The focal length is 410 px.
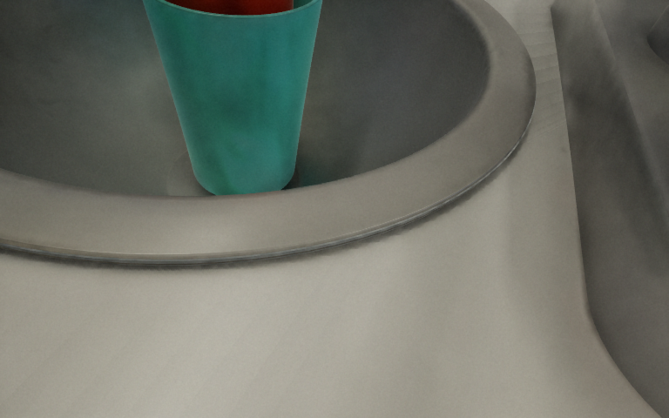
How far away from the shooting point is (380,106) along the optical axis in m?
0.157

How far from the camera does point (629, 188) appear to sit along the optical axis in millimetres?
60

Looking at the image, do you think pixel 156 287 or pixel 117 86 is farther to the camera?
pixel 117 86

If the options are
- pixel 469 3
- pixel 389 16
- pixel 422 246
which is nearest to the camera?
pixel 422 246

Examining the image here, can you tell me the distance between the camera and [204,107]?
116mm

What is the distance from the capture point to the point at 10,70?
4.88 inches

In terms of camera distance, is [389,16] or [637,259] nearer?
[637,259]

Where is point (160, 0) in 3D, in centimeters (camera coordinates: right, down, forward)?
(-4.0, -4.8, 9.6)

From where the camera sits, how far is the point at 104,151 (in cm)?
14.3

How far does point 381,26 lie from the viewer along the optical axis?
15.8 cm

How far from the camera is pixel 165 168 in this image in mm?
155

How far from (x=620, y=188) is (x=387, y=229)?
3.6cm

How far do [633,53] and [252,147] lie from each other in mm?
97

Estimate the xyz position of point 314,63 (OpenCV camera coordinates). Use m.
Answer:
(-0.008, -0.062, 0.175)

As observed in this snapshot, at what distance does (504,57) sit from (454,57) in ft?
0.088

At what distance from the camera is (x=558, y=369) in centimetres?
5.3

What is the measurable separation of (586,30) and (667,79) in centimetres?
3.1
